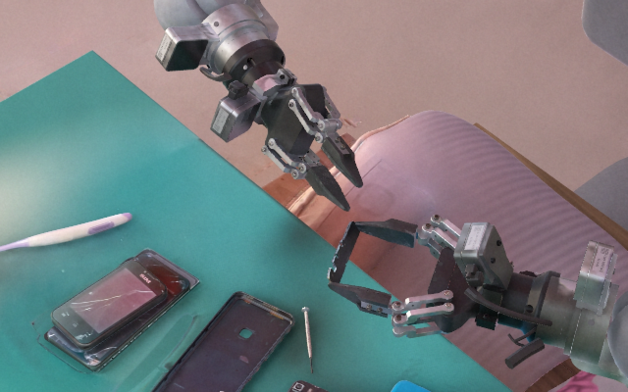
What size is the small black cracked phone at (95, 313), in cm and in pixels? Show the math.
True span ≈ 11.8 cm
Opposite edges: (63, 335), (153, 275)
Span in pixels = sqrt((153 - 63)^2 + (335 - 275)^2) = 108 px
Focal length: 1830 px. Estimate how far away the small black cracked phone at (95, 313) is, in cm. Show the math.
Depth = focal length * true span / span in pixels = 1830 * 11.8 / 108 = 199.9 cm
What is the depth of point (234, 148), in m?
3.23
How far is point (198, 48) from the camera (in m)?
1.85
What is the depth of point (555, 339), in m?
1.63
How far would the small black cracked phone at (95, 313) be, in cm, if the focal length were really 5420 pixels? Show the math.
Depth = focal length * true span / span in pixels = 5420 * 11.8 / 108 = 592.2 cm
